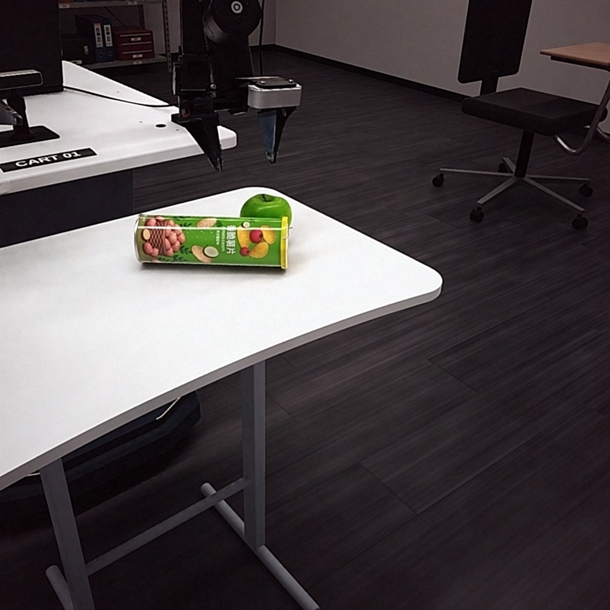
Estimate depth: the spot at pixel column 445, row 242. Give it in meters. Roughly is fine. 2.6 metres.
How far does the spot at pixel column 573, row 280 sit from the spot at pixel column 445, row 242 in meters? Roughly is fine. 0.5 metres.
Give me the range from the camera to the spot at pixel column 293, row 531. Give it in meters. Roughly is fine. 1.3 metres.
